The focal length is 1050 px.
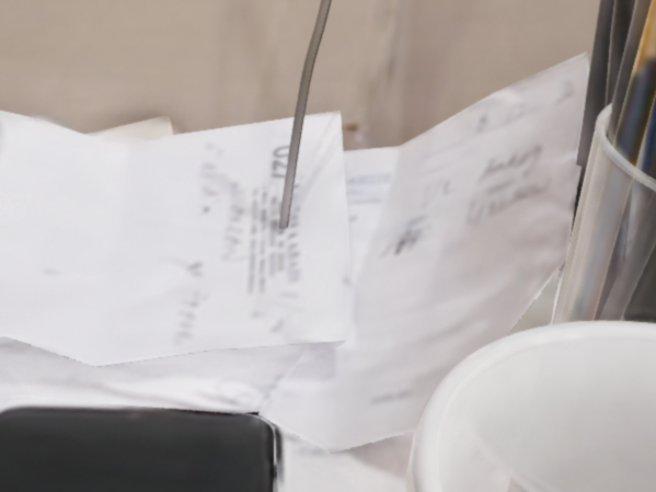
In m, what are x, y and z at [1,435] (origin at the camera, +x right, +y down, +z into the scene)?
(-0.084, 0.049, 0.268)

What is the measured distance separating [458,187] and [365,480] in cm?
8.7

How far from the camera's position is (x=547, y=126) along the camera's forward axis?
0.939 feet

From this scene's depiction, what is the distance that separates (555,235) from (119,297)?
0.123 metres

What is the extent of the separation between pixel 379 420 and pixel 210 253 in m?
0.082

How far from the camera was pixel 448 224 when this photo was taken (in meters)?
0.293

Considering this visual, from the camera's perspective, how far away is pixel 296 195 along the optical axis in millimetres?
336

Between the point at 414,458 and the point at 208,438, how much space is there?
142mm

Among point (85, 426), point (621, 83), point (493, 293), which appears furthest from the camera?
point (85, 426)

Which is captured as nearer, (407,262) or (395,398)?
(395,398)

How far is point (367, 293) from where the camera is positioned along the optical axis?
29.6 centimetres

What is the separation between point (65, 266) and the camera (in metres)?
0.308

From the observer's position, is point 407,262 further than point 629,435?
Yes

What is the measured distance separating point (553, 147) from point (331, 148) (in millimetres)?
97

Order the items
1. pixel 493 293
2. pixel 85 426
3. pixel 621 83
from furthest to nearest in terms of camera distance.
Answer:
pixel 85 426, pixel 493 293, pixel 621 83

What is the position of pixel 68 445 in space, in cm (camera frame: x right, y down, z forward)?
(-6.7, 5.1, 26.8)

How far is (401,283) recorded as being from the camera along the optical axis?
28.7 cm

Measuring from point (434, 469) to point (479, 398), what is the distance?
2.8 cm

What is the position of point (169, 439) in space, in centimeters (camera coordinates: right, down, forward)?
(-4.2, 5.1, 27.5)

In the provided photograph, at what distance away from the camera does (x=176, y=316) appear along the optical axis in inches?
11.57

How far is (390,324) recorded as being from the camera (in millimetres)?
280

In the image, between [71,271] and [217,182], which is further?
[217,182]

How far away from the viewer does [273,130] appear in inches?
14.37
